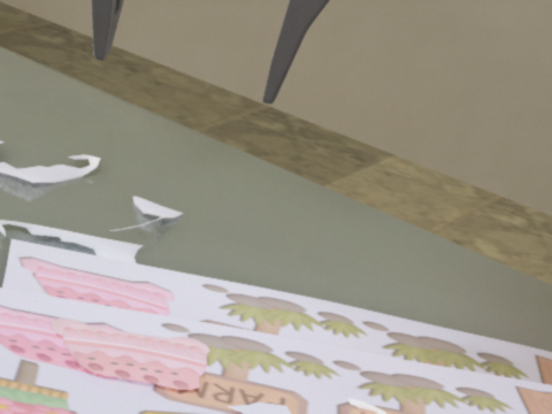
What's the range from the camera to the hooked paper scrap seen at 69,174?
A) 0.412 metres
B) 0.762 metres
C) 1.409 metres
B
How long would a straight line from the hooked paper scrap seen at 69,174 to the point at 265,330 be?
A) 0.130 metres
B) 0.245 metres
A
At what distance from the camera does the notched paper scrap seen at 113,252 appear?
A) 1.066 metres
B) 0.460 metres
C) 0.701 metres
C
